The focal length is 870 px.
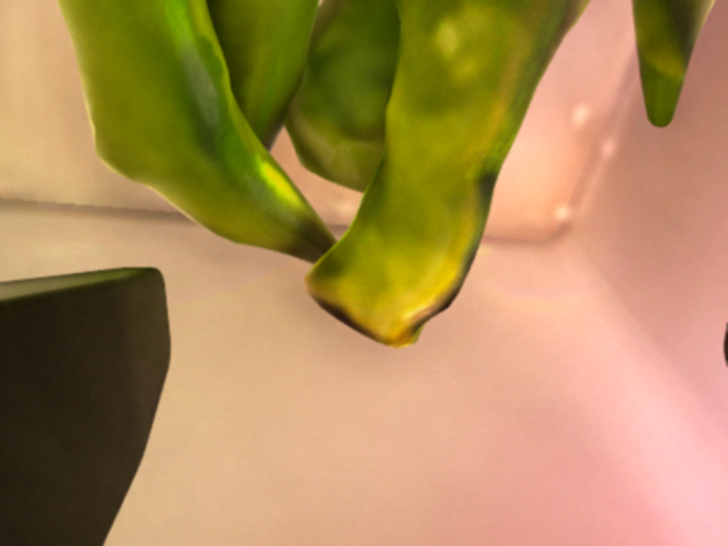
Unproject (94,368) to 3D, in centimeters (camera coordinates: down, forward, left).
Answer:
(0.8, 6.8, 2.1)

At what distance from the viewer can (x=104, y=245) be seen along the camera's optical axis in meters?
0.251

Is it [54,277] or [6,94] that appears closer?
[54,277]

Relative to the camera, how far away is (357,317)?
21.9 cm

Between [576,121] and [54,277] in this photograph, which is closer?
[54,277]

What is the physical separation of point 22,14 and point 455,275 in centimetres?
12.9

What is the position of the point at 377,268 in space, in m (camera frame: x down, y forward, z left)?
(-0.001, 0.216, -0.003)

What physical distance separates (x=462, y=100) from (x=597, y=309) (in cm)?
10.9

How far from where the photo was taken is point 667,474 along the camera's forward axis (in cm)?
22.8

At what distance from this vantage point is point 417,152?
200 mm

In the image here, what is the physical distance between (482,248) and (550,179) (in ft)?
0.104

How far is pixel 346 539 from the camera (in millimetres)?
193

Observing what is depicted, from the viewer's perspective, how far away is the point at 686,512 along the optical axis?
219mm

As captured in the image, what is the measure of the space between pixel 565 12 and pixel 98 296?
14.4 centimetres

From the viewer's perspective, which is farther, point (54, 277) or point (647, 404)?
point (647, 404)

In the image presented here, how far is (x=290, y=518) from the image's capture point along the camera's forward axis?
194 mm

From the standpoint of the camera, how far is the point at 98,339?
0.069m
